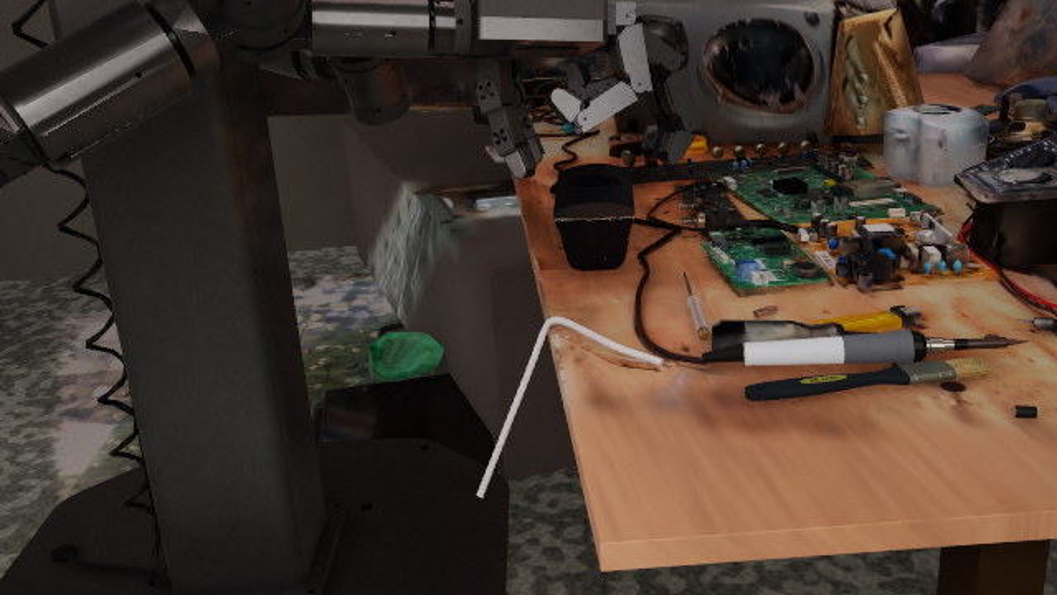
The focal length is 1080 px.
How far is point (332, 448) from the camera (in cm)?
139.6
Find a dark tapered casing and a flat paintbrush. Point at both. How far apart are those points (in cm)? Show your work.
Dark tapered casing: pixel (577, 240), depth ~ 94.2 cm
Flat paintbrush: pixel (826, 385), depth ~ 71.3 cm
Offset in the image plane ~ 18.8 cm
Depth offset = 94.2 - 71.3 = 22.9 cm
Straight-line distance = sqrt(offset in the image plane**2 + depth offset**2) = sqrt(18.8**2 + 22.9**2) = 29.6 cm
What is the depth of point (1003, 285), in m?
0.877
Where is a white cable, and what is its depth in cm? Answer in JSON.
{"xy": [613, 344], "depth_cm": 78.7}
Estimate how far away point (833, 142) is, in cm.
131.3
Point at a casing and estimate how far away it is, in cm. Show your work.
Location: (592, 194)
Edges: (556, 192), (632, 189)
Apparent size = sqrt((632 - 556)**2 + (192 - 189)**2) = 76 px
Physical size ~ 6.8 cm
Distance = focal length * physical size / apparent size = 1080 * 6.8 / 76 = 96.6 cm
